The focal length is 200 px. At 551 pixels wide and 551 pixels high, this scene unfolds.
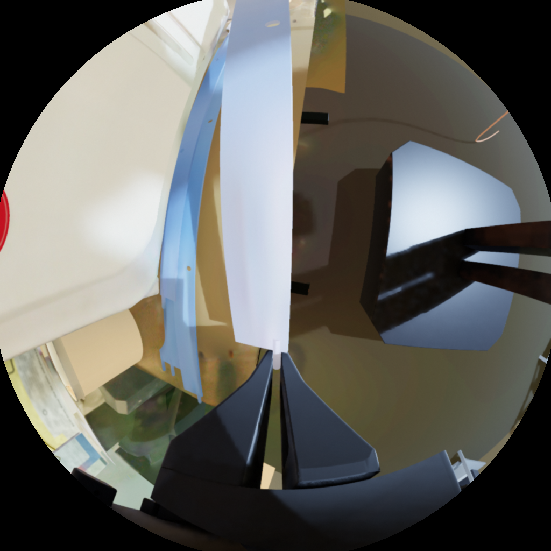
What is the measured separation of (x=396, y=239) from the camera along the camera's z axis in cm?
44.1

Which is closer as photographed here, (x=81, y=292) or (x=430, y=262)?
(x=81, y=292)

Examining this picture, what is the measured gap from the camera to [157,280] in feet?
0.650

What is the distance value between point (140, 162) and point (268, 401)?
184mm

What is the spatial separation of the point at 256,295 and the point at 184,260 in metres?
0.128

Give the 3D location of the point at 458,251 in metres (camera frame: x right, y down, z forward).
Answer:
(0.530, -0.069, 0.390)

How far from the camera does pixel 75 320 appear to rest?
0.289 feet

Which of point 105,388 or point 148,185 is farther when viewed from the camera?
point 105,388

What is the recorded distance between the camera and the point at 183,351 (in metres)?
0.198

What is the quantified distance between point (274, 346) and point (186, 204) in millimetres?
159

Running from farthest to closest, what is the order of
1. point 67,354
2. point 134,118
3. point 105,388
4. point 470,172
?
point 470,172, point 105,388, point 67,354, point 134,118

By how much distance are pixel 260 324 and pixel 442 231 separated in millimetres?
582

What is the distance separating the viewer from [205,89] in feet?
0.486

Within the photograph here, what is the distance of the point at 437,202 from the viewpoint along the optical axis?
391mm

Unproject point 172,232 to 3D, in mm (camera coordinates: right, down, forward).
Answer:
(-104, -43, 177)

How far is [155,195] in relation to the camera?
139mm

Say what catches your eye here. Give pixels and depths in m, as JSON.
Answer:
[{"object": "blue strip", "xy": [192, 368], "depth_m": 0.199}]

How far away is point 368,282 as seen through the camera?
23.40 inches
